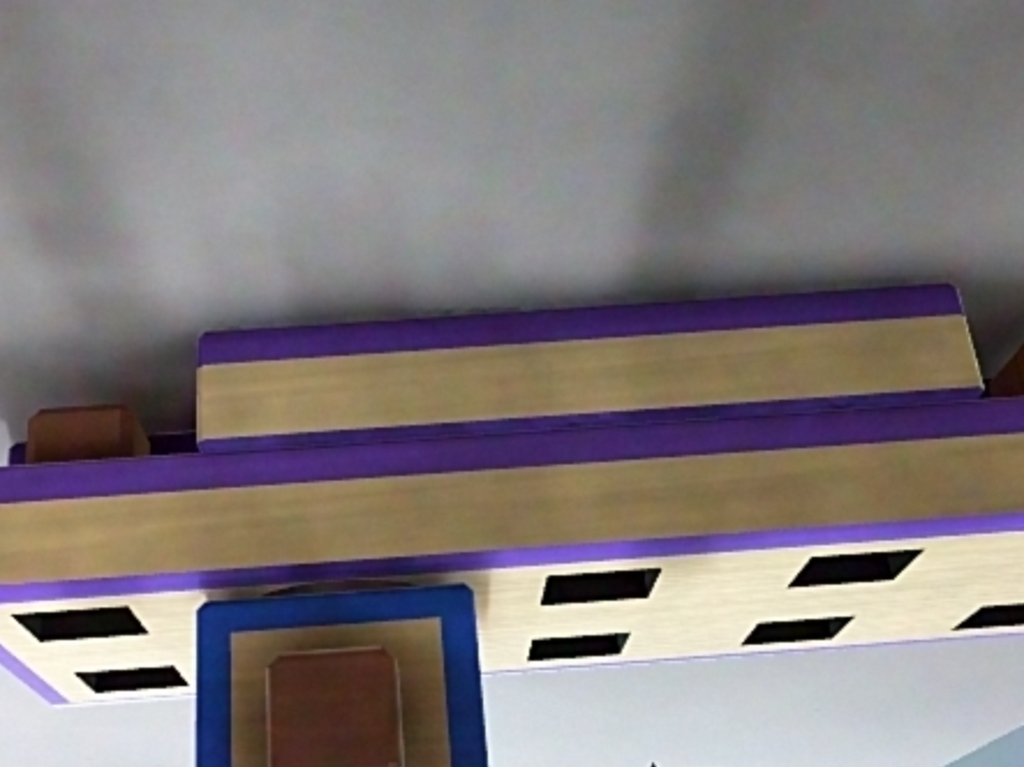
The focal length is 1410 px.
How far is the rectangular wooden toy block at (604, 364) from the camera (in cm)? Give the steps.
True size ≈ 9.5 cm
Edges: (197, 392), (970, 340)
Apparent size = √((970 − 197)² + (392 − 340)²) = 775 px
Distance = focal length × true size ÷ apparent size = 1410 × 9.5 ÷ 775 = 17.3 cm
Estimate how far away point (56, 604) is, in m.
0.16
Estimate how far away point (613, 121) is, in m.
0.14
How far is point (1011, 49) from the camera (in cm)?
13.4
